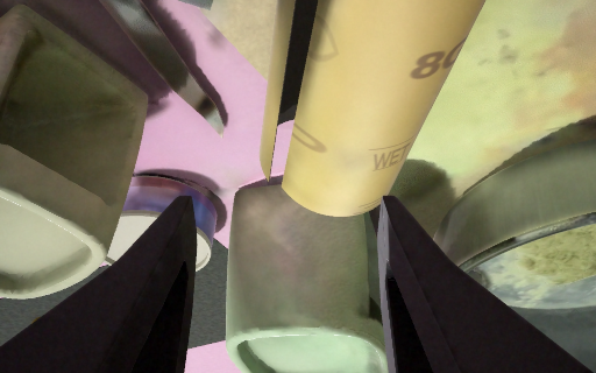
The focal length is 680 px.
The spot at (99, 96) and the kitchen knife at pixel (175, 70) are 39mm apart.
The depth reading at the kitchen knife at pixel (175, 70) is 321mm.
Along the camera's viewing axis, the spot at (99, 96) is 325mm out.
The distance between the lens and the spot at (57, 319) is 99mm.
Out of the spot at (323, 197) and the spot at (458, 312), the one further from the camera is the spot at (323, 197).
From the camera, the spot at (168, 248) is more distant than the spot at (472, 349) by 32mm.
